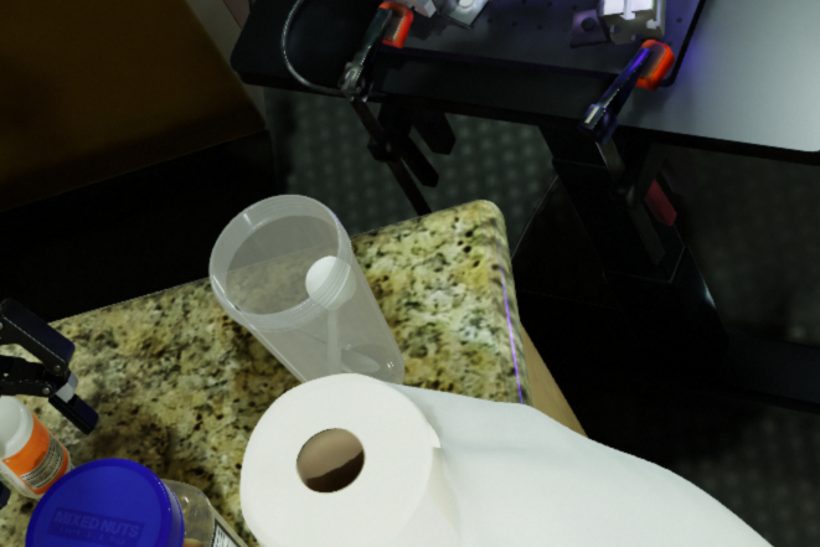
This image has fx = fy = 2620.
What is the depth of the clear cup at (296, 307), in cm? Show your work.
Real size: about 9.6 cm
Edges: (248, 329), (364, 277)
Apparent size = sqrt((364 - 248)^2 + (329 - 277)^2) = 127 px
Distance = focal length * real size / apparent size = 2620 * 9.6 / 127 = 198.0 cm
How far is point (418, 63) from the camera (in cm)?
240.8
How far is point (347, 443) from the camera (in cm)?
166.3
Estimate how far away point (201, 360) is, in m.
2.069
